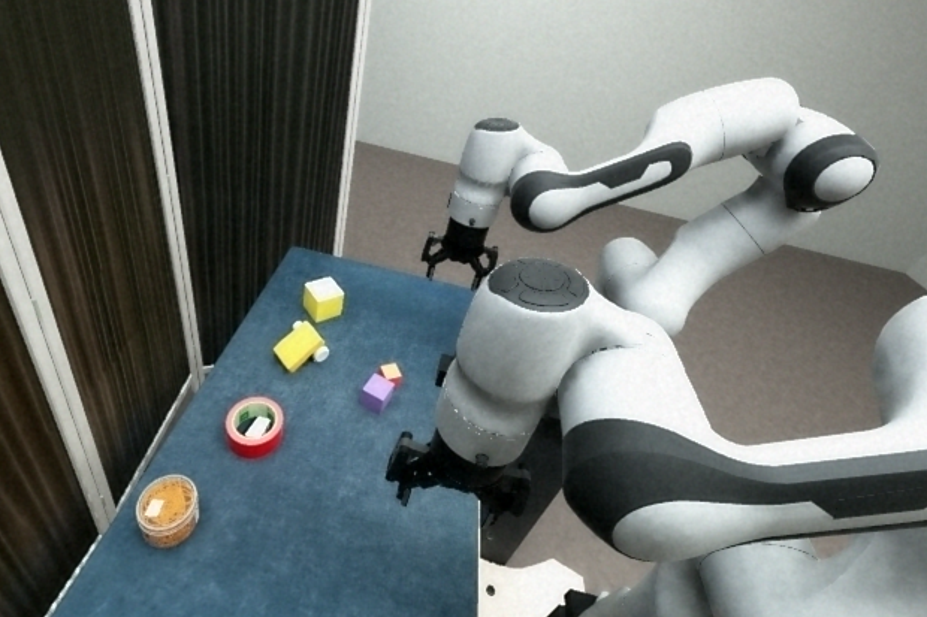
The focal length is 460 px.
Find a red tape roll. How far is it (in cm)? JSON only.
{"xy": [268, 405], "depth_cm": 88.1}
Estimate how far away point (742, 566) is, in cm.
44.7
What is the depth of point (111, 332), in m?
1.088
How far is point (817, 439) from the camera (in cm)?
26.9
